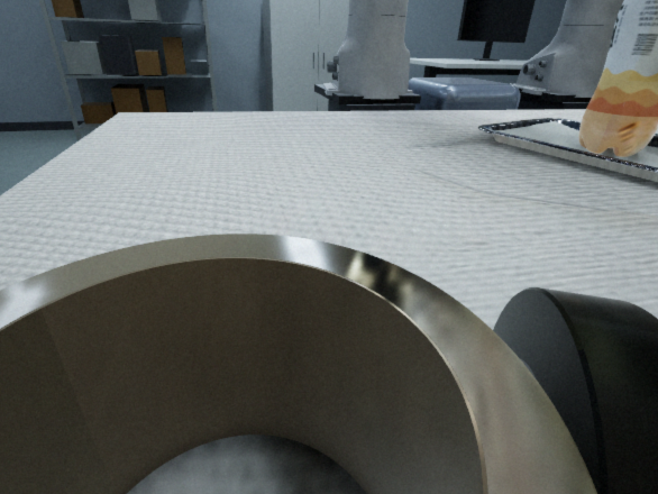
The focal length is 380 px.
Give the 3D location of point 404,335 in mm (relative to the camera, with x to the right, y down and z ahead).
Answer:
(14, 16, 72)

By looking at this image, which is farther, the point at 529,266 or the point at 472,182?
the point at 472,182

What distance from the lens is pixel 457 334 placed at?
0.066 meters

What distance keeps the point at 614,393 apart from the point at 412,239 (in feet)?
0.608

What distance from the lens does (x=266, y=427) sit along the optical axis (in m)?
0.114

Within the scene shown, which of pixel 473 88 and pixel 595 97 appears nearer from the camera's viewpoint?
pixel 595 97

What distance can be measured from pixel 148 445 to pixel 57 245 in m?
0.163

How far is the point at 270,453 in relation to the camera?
0.364ft

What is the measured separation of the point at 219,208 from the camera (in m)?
0.266

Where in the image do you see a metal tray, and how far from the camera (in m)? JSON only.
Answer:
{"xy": [631, 168], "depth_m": 0.361}

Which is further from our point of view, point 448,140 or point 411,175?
point 448,140

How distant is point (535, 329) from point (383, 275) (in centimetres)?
3.1

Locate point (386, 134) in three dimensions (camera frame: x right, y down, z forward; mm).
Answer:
(75, -147, 497)

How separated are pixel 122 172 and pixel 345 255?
0.308 meters

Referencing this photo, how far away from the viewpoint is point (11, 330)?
0.064 m

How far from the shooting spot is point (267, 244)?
92mm

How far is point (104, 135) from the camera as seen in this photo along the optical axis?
44.3 cm

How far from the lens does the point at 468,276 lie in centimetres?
19.9
